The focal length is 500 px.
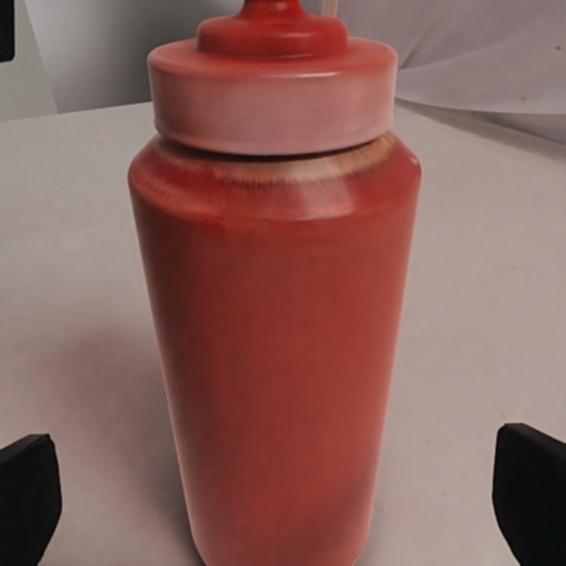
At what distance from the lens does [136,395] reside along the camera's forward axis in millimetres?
257

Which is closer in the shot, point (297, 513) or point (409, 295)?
point (297, 513)

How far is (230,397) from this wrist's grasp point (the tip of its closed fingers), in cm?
1.9

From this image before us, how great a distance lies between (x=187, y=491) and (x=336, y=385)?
0.246 ft

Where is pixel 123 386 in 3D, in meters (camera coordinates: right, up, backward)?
(-0.084, -0.054, -0.263)

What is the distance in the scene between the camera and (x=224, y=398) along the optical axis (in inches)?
4.72

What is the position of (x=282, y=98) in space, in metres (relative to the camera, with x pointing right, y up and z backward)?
(0.000, 0.032, -0.088)

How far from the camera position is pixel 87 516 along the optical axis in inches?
7.94

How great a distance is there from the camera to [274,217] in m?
0.092

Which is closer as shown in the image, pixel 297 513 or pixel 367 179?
pixel 367 179

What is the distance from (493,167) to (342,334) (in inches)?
19.11

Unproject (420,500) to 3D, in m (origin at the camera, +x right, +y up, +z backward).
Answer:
(0.057, -0.090, -0.207)

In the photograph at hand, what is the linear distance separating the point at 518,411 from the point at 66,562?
210 mm

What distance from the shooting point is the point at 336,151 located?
3.87 inches

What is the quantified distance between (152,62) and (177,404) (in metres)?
0.085

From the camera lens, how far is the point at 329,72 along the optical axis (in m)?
0.088

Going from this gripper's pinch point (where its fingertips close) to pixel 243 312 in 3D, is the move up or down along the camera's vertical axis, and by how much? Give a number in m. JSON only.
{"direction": "up", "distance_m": 0.036}

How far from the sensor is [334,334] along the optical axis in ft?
0.359

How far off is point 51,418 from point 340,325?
194mm

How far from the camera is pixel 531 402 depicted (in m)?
0.251

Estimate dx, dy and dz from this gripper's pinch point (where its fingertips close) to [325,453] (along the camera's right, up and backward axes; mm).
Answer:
(12, -2, -15)

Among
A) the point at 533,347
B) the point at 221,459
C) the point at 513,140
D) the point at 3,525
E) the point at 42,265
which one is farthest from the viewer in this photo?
the point at 513,140

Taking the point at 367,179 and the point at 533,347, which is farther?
the point at 533,347

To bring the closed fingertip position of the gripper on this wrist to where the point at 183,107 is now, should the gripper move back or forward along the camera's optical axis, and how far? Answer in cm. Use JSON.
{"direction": "back", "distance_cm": 2.1}

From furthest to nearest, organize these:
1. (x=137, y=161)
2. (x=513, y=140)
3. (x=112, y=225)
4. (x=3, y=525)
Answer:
(x=513, y=140), (x=112, y=225), (x=137, y=161), (x=3, y=525)

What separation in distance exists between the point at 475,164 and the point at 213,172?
1.645 ft

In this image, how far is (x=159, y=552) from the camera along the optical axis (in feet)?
0.622
